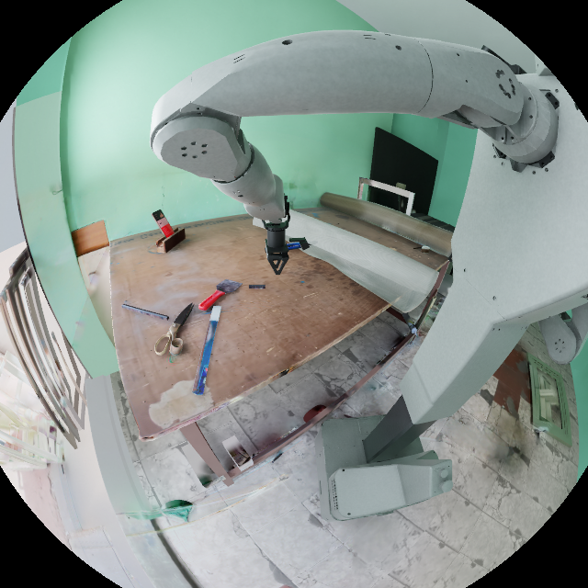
Does the whitish mesh roll at x=398, y=273 sit beyond the 60 in mark from the camera? Answer yes or no.
No.
is the scissors at x=177, y=343 closer than 40 in to the camera
Answer yes or no.
Yes.
Check whether the spot at pixel x=298, y=316 lies at a greater depth than the spot at pixel x=167, y=272. Answer yes or no.
No.
Let me know the depth of the long flat blue strip at x=206, y=361.
~20 in.
Depth comparison between the spot at pixel x=162, y=280 and the spot at pixel x=242, y=163: which is farther?
The spot at pixel x=162, y=280.
Given 10 in, is the red handled scraper at x=228, y=285 nearer the camera than that? Answer yes or no.
No.
Along the viewing direction, how far away is the spot at pixel x=213, y=169?
~12 in.
